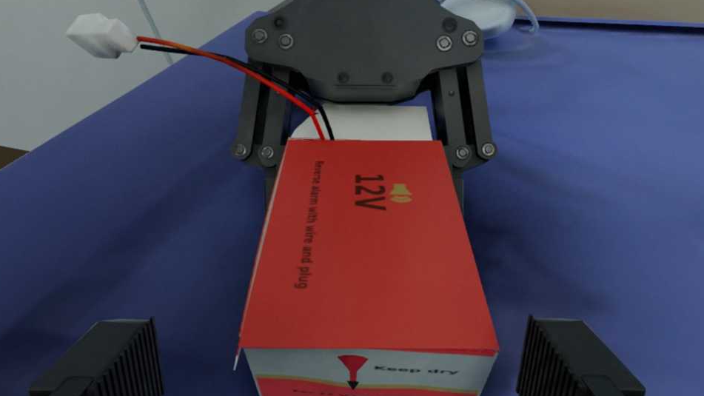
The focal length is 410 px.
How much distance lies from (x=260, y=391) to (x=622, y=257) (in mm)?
149

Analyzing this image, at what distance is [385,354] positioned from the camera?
3.49 inches

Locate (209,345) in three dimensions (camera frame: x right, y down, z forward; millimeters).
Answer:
(-47, 49, 137)

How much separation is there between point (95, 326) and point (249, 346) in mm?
29

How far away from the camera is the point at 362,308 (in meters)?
0.092

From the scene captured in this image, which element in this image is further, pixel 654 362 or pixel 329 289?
pixel 654 362

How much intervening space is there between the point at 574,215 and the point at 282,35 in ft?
0.484

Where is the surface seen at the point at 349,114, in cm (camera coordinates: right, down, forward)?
(-0.1, -3.4, 16.8)

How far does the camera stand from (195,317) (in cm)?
14.5

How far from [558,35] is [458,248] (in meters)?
0.333

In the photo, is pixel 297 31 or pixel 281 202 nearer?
pixel 281 202

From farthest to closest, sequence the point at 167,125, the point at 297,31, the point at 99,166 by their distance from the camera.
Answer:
the point at 167,125 > the point at 99,166 > the point at 297,31

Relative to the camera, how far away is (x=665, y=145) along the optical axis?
22.8 centimetres

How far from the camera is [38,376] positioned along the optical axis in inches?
5.12

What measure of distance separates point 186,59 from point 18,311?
0.230m

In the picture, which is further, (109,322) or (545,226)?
(545,226)

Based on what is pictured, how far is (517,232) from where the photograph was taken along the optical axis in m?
0.176

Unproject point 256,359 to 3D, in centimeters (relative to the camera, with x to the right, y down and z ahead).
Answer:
(-2.2, 3.7, 9.5)

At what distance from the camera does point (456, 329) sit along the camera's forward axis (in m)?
0.088

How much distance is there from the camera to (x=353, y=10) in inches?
6.09

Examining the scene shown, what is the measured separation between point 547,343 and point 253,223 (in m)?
0.139

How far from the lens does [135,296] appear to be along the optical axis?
0.153 m

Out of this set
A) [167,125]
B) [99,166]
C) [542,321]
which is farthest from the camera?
[167,125]
